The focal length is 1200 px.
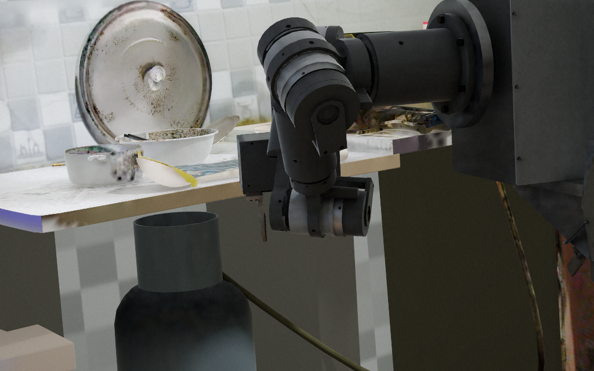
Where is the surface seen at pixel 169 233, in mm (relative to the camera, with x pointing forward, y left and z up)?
(2493, 267, -101)

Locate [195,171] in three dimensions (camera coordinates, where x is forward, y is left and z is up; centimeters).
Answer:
(233.0, 19.7, 2.8)

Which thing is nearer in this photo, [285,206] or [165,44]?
[285,206]

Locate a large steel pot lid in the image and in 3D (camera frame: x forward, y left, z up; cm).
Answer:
(173, 77), at (282.5, 29.2, 25.5)

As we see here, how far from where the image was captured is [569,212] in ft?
5.026

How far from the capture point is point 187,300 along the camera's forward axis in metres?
2.493

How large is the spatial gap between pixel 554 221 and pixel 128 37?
1.443m

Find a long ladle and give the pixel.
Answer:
[160,173]

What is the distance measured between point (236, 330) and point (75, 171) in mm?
510

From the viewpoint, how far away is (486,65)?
1.466 metres

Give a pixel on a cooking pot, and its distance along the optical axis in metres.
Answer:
[96,162], 2.252 metres

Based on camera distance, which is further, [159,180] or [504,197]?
[504,197]

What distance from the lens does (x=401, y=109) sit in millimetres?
2611

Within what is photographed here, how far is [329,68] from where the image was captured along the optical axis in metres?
1.416

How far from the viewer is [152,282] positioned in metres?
2.524

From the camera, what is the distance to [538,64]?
1.485 m

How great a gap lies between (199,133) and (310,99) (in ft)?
4.142

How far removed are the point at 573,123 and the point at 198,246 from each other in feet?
3.818

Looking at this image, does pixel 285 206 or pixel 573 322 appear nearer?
pixel 285 206

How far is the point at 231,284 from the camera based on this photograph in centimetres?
259.3
